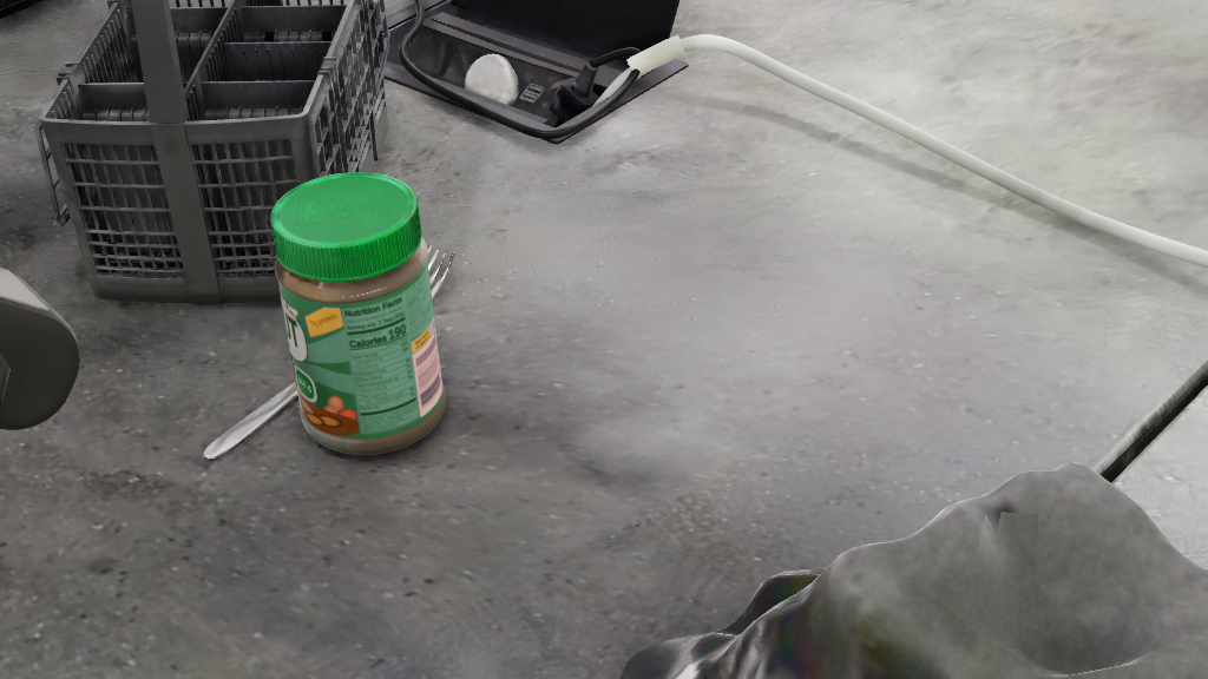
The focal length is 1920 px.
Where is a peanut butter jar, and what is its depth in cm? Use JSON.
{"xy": [361, 366], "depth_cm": 93.7}
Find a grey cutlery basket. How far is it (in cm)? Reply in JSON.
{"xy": [175, 157], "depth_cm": 103.7}
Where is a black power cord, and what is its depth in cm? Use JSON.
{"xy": [530, 131], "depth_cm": 123.1}
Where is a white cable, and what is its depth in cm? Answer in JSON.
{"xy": [695, 43], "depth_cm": 127.7}
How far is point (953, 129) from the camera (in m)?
1.221
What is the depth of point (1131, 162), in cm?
117.5
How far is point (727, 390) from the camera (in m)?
1.004
